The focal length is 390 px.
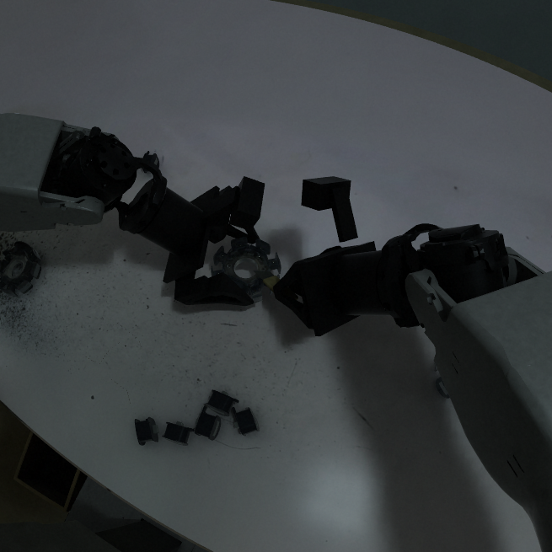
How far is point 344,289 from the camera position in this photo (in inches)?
13.09

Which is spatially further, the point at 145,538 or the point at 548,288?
the point at 145,538

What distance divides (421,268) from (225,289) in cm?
19.8

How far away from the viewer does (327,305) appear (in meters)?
0.345

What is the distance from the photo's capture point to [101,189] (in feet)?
1.046

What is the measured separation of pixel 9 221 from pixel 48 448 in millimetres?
1079

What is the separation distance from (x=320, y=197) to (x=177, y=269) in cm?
17.0

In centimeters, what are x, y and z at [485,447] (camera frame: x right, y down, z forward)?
(12.6, 10.4, 20.0)

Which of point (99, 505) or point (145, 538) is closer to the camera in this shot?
point (145, 538)

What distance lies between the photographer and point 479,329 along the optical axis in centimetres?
19.4

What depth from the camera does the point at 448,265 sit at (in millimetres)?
248

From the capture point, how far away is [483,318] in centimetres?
19.7

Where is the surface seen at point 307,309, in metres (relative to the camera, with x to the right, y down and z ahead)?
(0.029, 0.031, 0.363)

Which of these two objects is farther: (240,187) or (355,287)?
(240,187)

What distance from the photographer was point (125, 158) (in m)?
0.333

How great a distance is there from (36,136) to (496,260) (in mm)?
398

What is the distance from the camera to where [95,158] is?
1.031 ft
